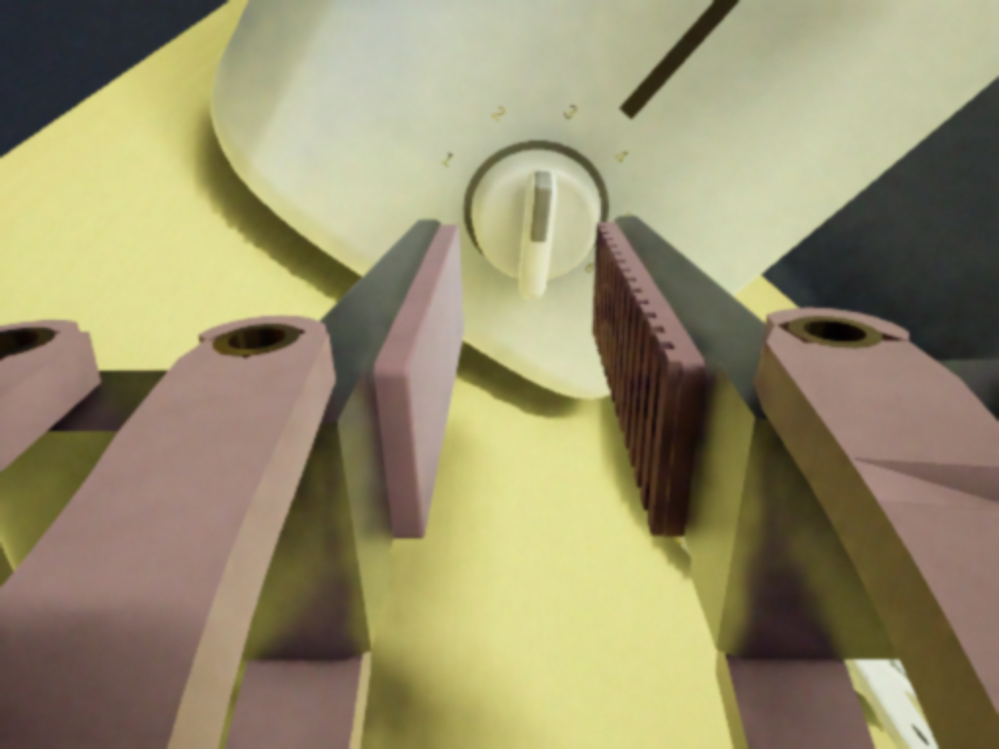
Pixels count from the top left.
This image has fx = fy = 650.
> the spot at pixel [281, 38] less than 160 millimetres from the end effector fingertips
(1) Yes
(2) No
(1)
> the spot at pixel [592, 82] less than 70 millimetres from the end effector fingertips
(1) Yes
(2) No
(1)
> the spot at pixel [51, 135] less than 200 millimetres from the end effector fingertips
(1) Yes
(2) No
(1)
